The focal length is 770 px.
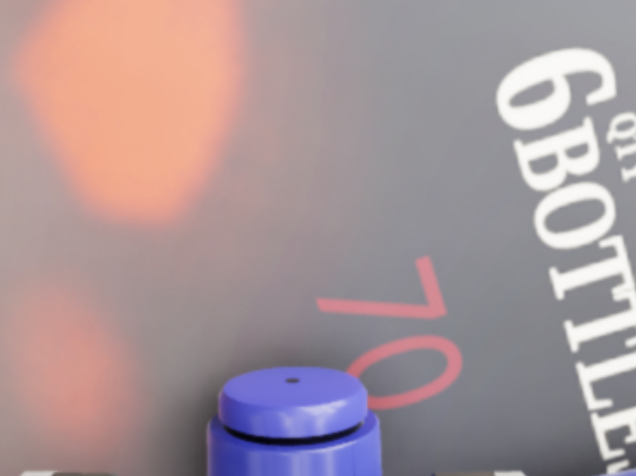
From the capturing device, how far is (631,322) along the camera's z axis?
160mm

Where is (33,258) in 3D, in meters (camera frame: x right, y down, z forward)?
(-0.059, 0.004, 0.158)

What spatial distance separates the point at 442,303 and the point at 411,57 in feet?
0.16

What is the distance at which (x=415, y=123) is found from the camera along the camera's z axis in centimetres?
15.4

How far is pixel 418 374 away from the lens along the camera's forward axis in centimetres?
16.1

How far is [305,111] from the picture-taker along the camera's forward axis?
0.505 feet

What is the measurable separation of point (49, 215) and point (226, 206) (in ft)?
0.12

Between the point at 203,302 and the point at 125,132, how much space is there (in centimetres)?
3.8

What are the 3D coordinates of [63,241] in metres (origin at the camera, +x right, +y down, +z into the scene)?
(-0.052, 0.001, 0.158)

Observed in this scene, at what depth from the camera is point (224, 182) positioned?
0.16 m

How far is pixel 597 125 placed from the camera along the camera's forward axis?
15.4 cm

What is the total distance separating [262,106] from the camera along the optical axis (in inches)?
6.06

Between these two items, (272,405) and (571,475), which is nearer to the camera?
(272,405)

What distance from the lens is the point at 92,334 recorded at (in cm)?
16.0

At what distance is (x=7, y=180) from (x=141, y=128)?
29mm

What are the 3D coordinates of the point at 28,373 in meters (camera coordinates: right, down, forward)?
(-0.061, 0.029, 0.161)

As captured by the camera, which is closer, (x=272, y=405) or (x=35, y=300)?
(x=272, y=405)

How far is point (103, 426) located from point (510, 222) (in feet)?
0.31

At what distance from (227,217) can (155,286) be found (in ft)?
0.07

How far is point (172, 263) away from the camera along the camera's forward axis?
15.8 centimetres

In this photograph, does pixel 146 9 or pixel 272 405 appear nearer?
pixel 272 405
